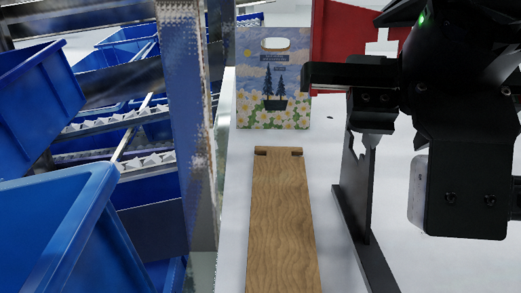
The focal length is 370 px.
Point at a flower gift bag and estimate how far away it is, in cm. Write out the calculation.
Position in the image: (263, 72)
Opposite edges: (272, 27), (274, 129)
Size in the image = sqrt((274 - 272)^2 + (129 - 27)^2) = 102 px
True size ≈ 15.7 cm
Depth = focal length * true size / size in the image = 370 * 15.7 / 102 = 57.0 cm
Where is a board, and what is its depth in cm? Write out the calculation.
Position in the image: (277, 205)
Opposite edges: (249, 219), (311, 219)
Size in the image = 311 - 249 = 62 px
True size ≈ 6.9 cm
Depth = focal length * true size / size in the image = 370 * 6.9 / 62 = 41.2 cm
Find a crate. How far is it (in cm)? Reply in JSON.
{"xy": [137, 40], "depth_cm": 204.7}
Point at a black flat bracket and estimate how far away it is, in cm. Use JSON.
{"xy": [354, 202], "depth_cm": 39.6}
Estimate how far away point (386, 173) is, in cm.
50.8
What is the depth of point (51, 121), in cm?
85.5
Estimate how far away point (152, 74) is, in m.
1.07
